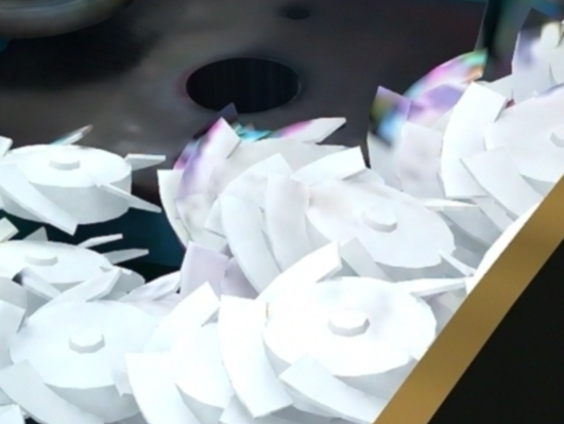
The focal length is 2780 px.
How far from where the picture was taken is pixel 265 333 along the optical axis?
50.8cm

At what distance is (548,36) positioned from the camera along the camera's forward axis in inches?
23.18

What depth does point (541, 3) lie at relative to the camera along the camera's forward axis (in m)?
0.658

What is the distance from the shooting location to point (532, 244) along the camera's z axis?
18.5 cm

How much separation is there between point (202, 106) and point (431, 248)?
0.174 m

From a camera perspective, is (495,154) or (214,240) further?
(214,240)

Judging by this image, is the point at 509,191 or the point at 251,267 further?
the point at 251,267

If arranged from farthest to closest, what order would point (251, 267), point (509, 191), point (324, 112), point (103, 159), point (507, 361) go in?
point (324, 112), point (103, 159), point (251, 267), point (509, 191), point (507, 361)

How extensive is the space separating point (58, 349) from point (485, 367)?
39.9 centimetres

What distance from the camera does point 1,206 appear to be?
0.658 meters

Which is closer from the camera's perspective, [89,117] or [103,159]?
[103,159]

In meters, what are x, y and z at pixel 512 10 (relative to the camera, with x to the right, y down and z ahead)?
(0.055, -0.048, 0.666)

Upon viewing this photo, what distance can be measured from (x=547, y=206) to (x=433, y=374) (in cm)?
2.0

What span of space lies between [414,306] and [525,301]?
13.10 inches

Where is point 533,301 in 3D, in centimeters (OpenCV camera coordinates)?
(1.7, 0.6, 18.4)

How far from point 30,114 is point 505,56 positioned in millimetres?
128

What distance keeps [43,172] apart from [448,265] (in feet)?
0.434

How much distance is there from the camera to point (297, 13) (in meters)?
0.761

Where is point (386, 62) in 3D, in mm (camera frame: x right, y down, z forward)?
(28, -40, 737)

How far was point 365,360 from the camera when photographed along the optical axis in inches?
19.70

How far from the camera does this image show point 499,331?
0.179m

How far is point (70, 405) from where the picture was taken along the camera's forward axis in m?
0.562

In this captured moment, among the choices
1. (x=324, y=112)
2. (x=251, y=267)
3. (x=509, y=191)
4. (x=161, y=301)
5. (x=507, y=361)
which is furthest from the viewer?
(x=324, y=112)
